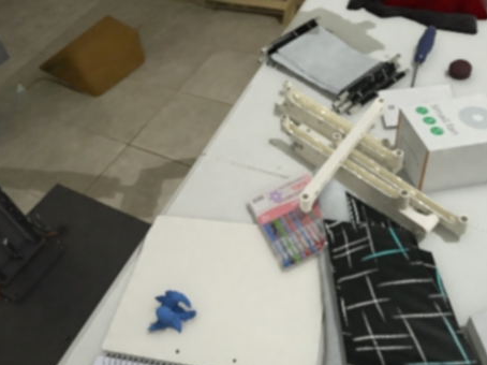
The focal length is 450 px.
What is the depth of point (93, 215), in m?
1.32
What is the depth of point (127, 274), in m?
0.71
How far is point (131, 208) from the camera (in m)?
1.80
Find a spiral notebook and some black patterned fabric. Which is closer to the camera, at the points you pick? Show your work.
Spiral notebook: at (230, 322), depth ~ 63.4 cm
Black patterned fabric: at (394, 334), depth ~ 56.4 cm
Comparison: 56.4 < 63.4
Answer: black patterned fabric
